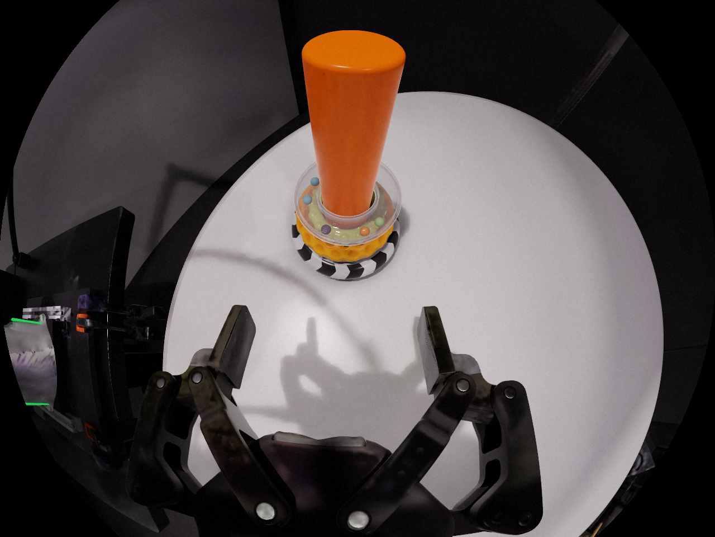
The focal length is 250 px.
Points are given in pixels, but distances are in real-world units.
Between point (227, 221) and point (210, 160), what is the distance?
151.0cm

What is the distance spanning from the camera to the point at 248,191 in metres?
0.264

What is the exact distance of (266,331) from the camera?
0.740 ft

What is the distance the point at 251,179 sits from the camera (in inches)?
10.57

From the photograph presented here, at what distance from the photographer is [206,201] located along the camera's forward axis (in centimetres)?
145.3

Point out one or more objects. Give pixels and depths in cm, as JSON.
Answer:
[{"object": "clear ring", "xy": [362, 227], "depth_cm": 16.6}, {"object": "orange rod", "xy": [338, 74], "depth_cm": 6.5}]

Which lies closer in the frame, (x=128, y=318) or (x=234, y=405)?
(x=234, y=405)

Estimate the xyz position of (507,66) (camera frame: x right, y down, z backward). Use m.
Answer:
(0.547, -0.734, -0.567)

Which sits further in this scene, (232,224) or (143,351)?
(143,351)

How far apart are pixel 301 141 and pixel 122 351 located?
431 mm

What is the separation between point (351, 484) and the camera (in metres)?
0.054

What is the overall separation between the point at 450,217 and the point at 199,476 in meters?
0.430

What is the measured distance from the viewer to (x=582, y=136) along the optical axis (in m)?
0.543

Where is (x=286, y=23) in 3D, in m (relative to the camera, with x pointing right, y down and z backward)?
(-0.420, -1.446, -0.899)

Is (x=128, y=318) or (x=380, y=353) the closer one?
(x=380, y=353)

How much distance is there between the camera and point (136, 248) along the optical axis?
1.203 meters

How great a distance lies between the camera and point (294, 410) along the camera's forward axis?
0.207 m

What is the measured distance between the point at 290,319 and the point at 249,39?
155.1 centimetres
